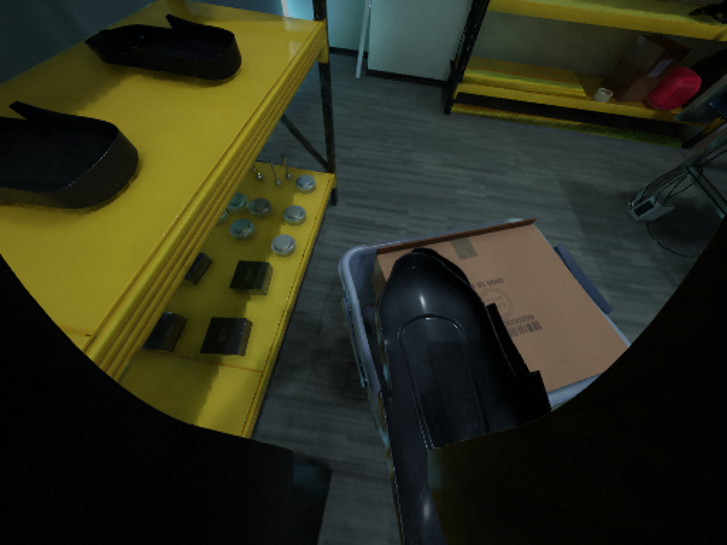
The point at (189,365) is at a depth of 711 mm.
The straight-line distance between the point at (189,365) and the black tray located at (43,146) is 607 mm.
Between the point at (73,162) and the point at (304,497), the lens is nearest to the point at (73,162).
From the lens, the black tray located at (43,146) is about 346 mm away.
